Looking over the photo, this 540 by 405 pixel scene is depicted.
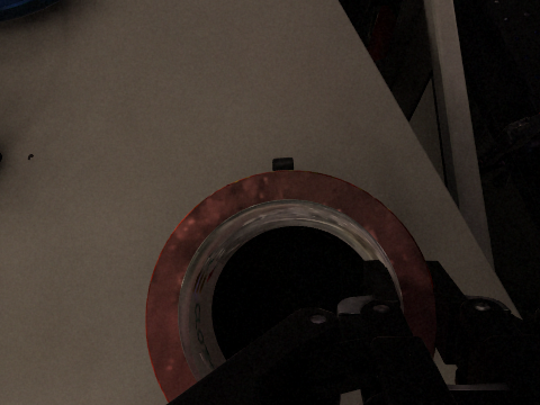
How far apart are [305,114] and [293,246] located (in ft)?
0.485

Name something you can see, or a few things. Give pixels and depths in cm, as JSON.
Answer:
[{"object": "red tape roll", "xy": [253, 201], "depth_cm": 15.5}]

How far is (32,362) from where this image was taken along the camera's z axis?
290 millimetres

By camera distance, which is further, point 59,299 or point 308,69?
point 308,69

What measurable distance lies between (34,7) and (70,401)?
11.75 inches

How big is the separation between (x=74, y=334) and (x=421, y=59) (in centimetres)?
48.6

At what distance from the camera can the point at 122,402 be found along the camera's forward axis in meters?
0.279

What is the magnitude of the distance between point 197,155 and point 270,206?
0.175m

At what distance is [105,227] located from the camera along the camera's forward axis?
31.3 centimetres

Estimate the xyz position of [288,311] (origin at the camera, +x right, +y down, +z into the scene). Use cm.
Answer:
(0.9, 5.1, 20.1)

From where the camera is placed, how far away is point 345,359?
0.379ft

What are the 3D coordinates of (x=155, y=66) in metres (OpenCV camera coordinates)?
(-0.090, -0.108, 0.349)

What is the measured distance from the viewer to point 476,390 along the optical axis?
88mm

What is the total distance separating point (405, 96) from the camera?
625 millimetres

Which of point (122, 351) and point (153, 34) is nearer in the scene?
point (122, 351)

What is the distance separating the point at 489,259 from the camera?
1.137 feet

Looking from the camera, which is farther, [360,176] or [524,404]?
[360,176]

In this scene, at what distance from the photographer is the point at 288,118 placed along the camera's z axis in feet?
1.073
